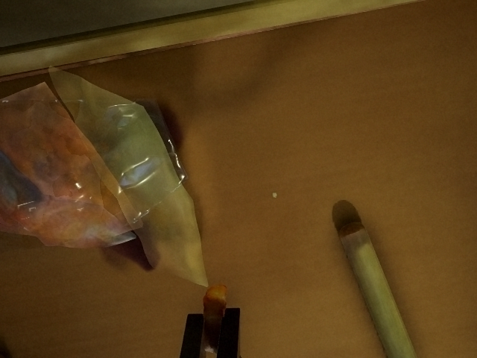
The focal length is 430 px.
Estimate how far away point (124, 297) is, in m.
0.21
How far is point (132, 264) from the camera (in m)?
0.20
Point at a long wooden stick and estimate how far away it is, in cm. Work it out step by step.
Location: (394, 330)
Edge pixels: (364, 297), (389, 287)
Apparent size = √((389 - 364)² + (297 - 287)²) = 27 px
Real size ≈ 1.2 cm
Depth = focal length · real size / apparent size = 430 · 1.2 / 27 = 19.1 cm
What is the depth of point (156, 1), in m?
0.12
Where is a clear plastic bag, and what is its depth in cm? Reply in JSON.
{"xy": [136, 180], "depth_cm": 16.4}
